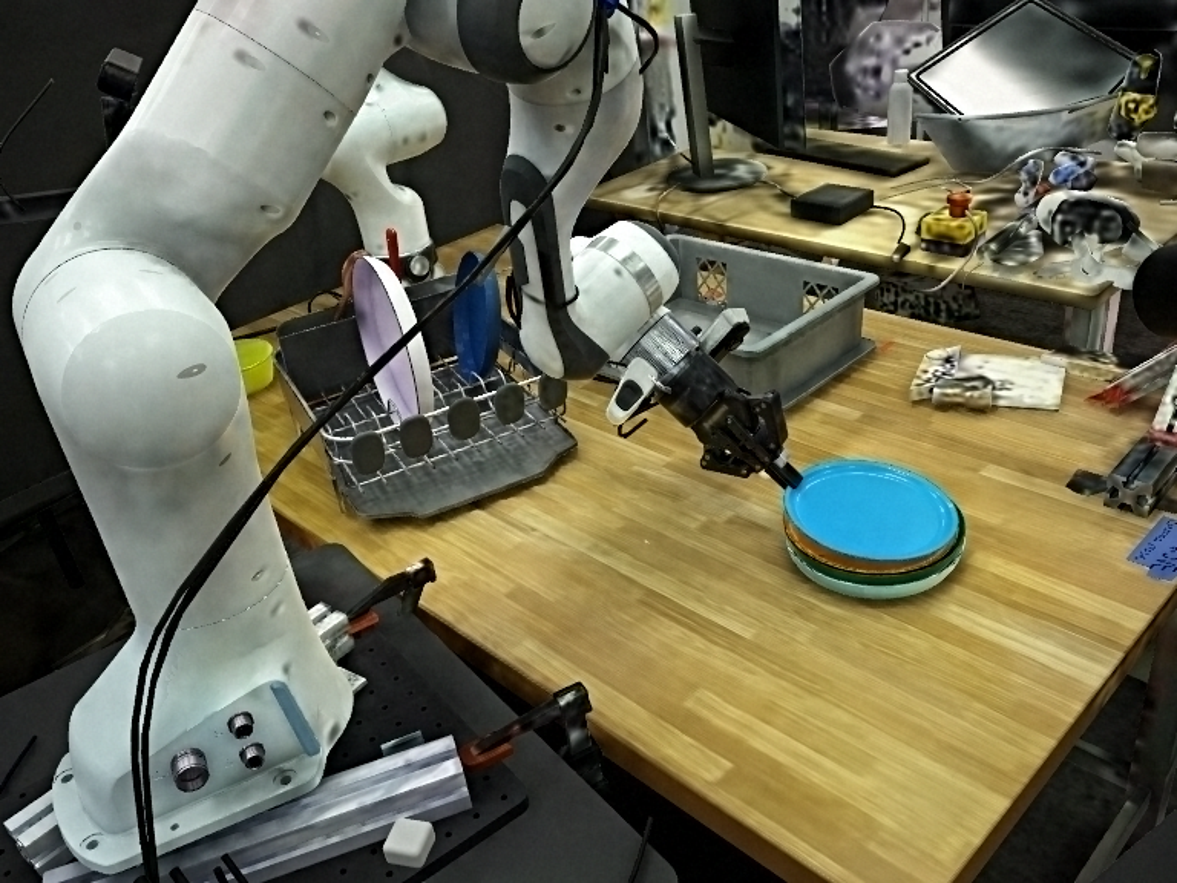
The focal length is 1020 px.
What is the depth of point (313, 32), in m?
0.589
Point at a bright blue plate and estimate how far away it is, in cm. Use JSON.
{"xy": [869, 494], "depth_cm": 110.0}
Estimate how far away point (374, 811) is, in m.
0.752
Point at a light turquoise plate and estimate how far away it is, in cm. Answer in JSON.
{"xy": [826, 581], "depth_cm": 103.8}
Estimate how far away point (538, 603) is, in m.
1.090
